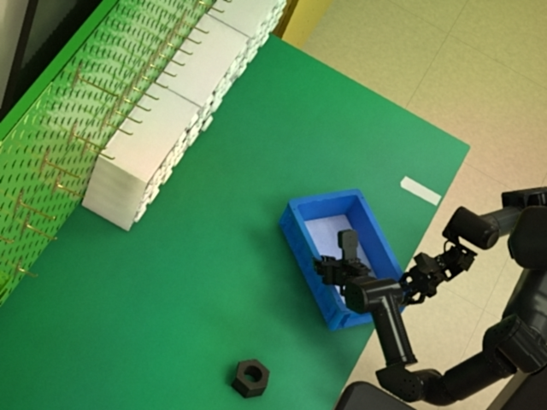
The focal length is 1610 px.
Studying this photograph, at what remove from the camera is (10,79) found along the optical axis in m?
3.35

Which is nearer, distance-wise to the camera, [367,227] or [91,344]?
[91,344]

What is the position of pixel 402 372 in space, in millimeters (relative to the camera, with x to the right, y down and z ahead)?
(322, 420, 4020)

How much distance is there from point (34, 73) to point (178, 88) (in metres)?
1.02

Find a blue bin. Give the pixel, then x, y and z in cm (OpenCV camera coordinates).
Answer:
(297,207), at (6.5, 0.6, 447.2)

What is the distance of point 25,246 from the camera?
13.102ft

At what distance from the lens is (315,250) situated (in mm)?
4399

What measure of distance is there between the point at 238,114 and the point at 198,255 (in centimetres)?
54.7

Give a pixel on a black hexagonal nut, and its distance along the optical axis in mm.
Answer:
[250,389], 4146 mm

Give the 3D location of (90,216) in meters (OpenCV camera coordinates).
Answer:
(-0.500, 0.031, 4.383)

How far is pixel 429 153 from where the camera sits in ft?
16.09

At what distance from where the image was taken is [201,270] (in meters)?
4.39

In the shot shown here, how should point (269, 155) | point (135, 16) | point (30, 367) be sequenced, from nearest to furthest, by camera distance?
point (135, 16), point (30, 367), point (269, 155)

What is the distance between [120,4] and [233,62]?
1.10m

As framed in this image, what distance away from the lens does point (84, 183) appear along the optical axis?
14.137 feet

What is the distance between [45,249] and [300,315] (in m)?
0.71

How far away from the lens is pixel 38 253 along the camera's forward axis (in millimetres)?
4261

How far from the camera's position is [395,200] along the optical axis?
4.75 meters

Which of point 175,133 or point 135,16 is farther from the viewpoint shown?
point 175,133
